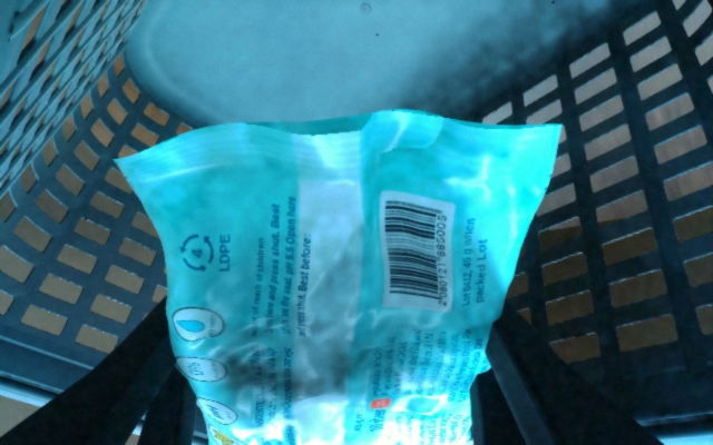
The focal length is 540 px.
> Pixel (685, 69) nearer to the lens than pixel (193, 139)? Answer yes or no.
no
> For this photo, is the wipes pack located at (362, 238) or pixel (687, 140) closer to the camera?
I'd say the wipes pack located at (362, 238).
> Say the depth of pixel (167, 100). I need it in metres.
The camera is 0.453 meters from pixel (167, 100).
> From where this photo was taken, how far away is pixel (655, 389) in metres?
About 0.236 meters from the camera.
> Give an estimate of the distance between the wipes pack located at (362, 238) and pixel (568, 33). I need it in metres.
Close to 0.323 meters.
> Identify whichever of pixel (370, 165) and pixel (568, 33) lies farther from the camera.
Pixel (568, 33), I'd say.
